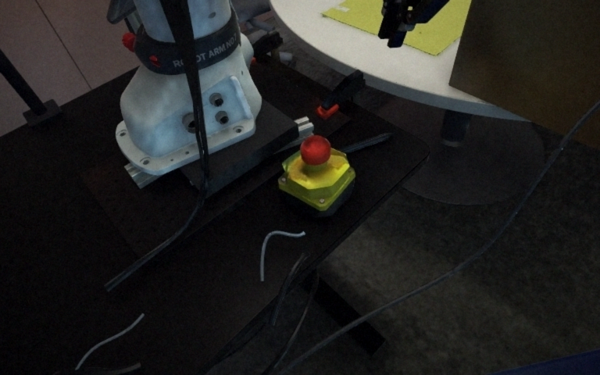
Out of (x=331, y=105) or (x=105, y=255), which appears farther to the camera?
(x=331, y=105)

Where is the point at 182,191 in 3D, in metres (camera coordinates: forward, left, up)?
(0.545, 0.171, -0.006)

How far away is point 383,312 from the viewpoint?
46.41 inches

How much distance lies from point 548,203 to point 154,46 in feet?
4.731

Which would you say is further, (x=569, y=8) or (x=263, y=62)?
(x=263, y=62)

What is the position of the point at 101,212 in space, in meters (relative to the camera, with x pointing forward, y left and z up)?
(0.550, 0.291, -0.037)

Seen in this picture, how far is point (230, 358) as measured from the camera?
3.722 ft

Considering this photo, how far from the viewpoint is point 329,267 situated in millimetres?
1292

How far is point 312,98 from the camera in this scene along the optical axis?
65.1 cm

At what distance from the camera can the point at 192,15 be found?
425mm

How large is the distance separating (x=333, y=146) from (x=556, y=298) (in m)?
1.017

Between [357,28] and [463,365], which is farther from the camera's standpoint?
[463,365]

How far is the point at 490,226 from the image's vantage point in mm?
1335

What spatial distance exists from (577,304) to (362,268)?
2.144ft

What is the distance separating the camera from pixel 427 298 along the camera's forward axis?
119.2cm

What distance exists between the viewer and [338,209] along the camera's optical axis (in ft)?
1.687

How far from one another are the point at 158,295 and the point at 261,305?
12.9 centimetres

